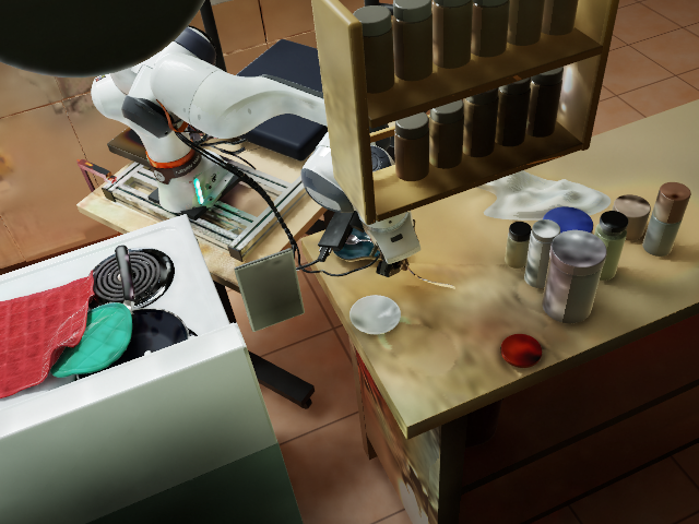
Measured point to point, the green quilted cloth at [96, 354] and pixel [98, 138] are 146cm apart.
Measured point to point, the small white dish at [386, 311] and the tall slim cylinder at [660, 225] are 56cm apart.
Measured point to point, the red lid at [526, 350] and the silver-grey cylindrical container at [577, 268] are 18cm apart.
